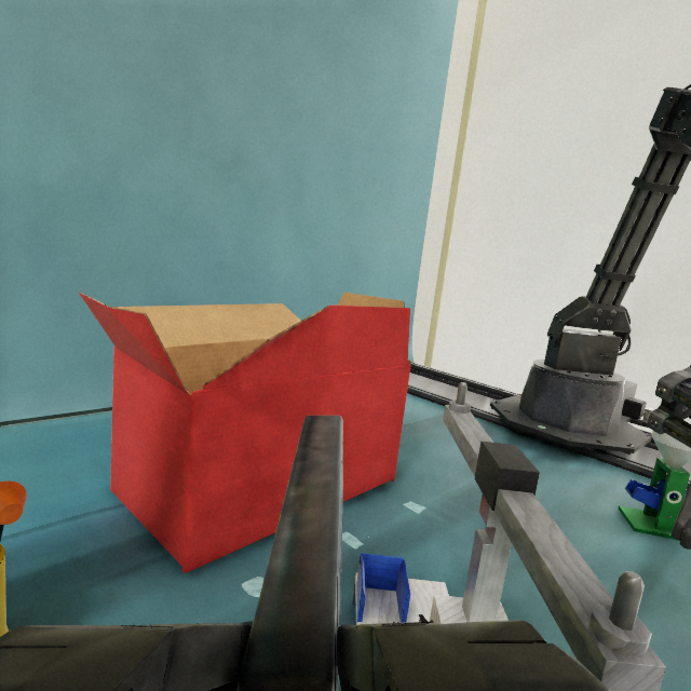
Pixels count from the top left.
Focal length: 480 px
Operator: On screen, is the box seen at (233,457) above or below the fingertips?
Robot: In the frame, the box seen at (233,457) is above the fingertips.
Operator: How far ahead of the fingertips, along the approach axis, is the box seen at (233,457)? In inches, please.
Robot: 8.2 inches or so.
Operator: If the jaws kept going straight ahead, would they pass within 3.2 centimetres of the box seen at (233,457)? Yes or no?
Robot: No
